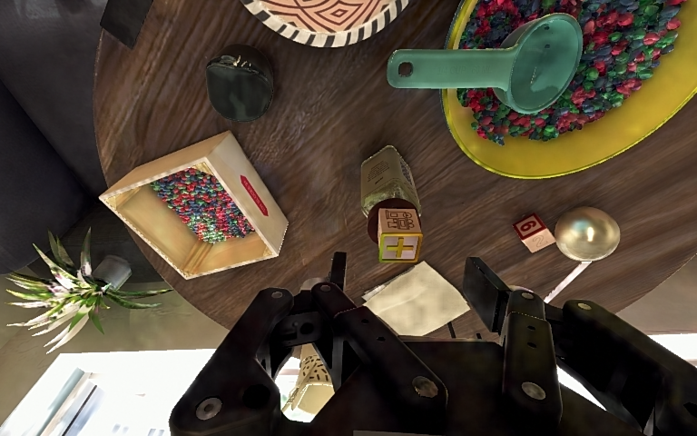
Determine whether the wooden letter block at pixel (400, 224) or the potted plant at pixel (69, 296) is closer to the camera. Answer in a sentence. The wooden letter block at pixel (400, 224) and the potted plant at pixel (69, 296) differ in depth, and the closer of them is the wooden letter block.
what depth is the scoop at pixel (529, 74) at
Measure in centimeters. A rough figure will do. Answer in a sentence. Relative to the camera, the scoop at pixel (529, 74) sits at a depth of 23 cm.
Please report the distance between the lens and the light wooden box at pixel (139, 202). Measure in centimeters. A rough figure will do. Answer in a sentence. The depth of the light wooden box at pixel (139, 202) is 32 cm.
